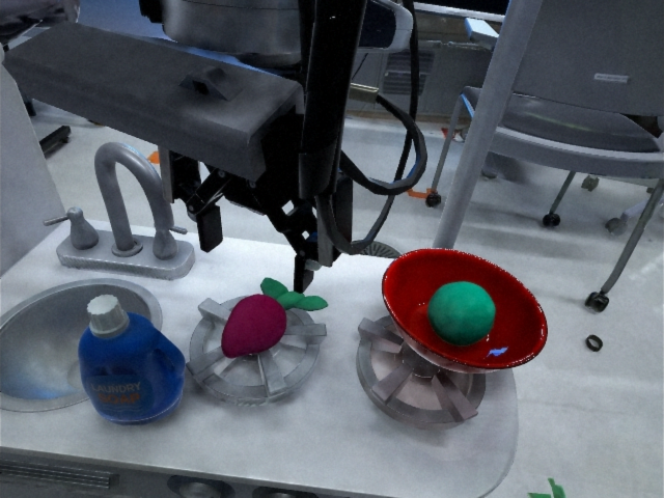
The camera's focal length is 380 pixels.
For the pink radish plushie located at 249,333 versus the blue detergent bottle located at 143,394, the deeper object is the pink radish plushie.
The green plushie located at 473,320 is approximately 64 millimetres in width.
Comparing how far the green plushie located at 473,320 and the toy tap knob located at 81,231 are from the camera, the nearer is the green plushie.
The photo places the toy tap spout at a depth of 369 millimetres.
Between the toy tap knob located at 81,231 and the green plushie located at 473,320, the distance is 444 millimetres.
